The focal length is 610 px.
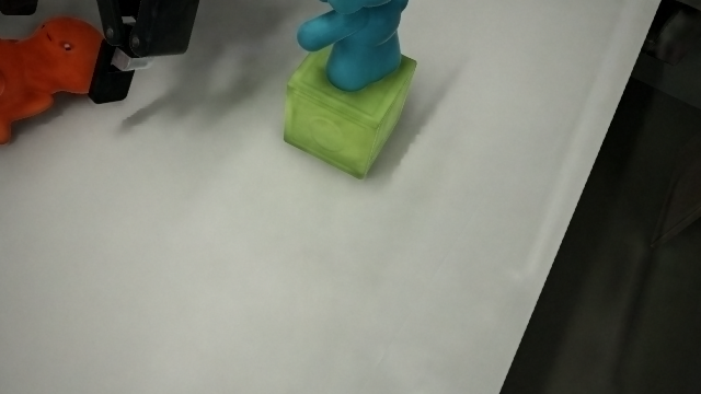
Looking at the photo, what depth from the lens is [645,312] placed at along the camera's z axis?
117.1 centimetres

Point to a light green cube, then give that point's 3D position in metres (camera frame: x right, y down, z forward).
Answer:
(309,120), at (-0.023, -0.043, 0.339)

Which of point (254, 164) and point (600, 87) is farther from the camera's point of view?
point (600, 87)

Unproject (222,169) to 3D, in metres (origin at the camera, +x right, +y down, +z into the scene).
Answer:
(-0.074, -0.016, 0.353)

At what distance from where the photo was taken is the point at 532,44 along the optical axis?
43.7 cm

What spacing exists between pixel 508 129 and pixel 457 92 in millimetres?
42

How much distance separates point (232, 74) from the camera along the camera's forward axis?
1.275 ft

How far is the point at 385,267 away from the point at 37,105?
0.215 metres

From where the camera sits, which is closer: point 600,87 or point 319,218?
point 319,218

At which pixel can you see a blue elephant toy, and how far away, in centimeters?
(357, 64), 30.9 centimeters

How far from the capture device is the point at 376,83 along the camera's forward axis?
33.0 cm

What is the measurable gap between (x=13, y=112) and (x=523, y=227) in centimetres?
29.7

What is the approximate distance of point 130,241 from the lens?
12.77 inches

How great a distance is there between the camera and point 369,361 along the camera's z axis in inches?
12.16

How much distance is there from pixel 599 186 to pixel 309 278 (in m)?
1.129

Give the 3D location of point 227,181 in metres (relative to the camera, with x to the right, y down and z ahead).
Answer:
(-0.071, -0.009, 0.350)

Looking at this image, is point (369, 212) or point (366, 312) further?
point (369, 212)

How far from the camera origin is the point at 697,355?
44.91 inches

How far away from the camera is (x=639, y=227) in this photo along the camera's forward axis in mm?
1267
